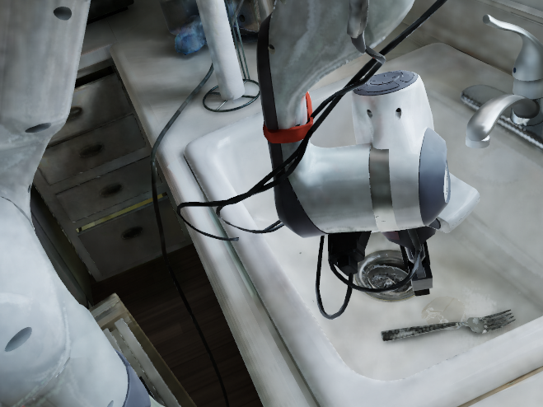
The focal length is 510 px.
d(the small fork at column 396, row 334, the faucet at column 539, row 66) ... 421 millimeters
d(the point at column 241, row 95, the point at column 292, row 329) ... 592 millimeters
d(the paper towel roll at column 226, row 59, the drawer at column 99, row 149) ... 770 millimeters
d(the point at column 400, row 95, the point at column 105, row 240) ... 1467 millimeters
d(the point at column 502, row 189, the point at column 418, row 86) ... 360 millimeters
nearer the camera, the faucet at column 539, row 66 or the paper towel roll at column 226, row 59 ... The faucet
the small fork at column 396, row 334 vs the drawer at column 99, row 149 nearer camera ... The small fork
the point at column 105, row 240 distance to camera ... 1797 millimeters
